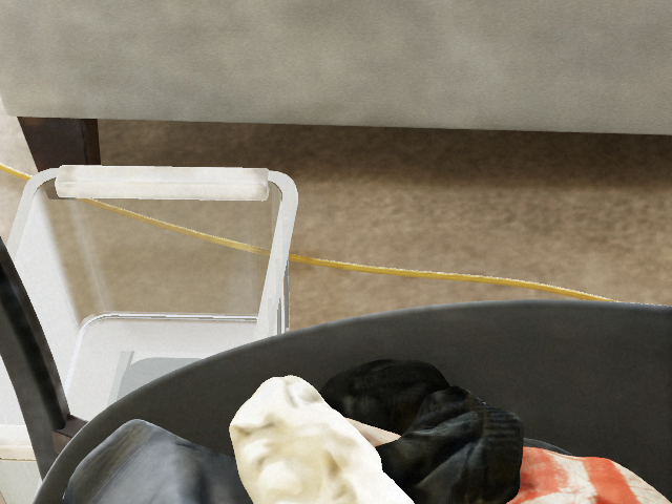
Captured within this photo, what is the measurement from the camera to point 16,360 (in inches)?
57.85

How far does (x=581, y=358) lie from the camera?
4.778ft

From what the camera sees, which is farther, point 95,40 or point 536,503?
point 95,40

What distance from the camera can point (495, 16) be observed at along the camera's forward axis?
2029 mm

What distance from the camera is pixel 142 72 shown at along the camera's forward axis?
84.80 inches

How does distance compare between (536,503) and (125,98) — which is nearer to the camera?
(536,503)

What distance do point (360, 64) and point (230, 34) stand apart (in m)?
0.117

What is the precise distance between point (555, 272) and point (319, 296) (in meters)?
0.218

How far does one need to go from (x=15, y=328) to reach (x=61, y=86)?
0.762 m

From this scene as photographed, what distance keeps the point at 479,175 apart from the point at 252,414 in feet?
3.437

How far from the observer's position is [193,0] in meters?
2.063

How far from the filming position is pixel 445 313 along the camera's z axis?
1498mm

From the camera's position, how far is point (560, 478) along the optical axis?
1.258 m

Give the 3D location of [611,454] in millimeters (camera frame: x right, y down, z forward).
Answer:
(161, 118, 1395)

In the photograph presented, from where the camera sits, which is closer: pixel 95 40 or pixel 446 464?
pixel 446 464

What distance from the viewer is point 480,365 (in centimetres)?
145.8

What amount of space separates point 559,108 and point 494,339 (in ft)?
2.219

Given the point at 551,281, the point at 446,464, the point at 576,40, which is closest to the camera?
the point at 446,464

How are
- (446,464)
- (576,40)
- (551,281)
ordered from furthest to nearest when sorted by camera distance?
(551,281), (576,40), (446,464)

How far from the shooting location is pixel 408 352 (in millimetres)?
1472

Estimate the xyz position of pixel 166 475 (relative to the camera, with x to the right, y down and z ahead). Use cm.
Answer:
(-9.2, 12.2, 130.3)

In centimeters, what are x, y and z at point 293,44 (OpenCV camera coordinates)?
(-3.7, -18.2, 209.4)

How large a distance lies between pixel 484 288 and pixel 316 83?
0.244 metres
